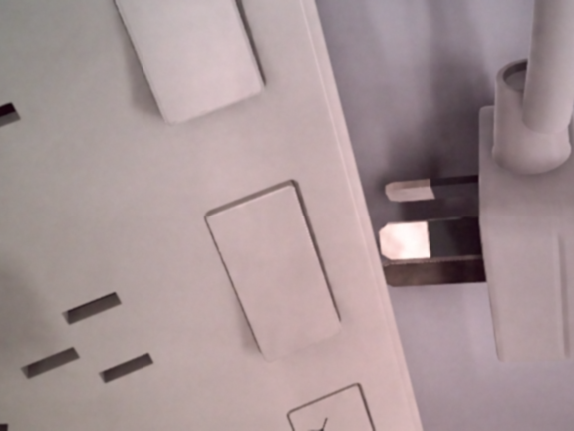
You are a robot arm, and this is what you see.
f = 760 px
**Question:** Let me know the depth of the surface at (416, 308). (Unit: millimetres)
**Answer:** Looks like 164 millimetres.

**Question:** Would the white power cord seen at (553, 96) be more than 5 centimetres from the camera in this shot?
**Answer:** yep

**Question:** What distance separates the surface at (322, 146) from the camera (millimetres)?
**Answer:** Close to 104 millimetres.

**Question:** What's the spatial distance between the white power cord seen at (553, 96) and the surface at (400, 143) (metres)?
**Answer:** 0.040 metres or so.

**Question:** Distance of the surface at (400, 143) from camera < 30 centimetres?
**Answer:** yep

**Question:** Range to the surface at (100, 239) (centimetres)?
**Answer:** 10.2 centimetres, roughly.

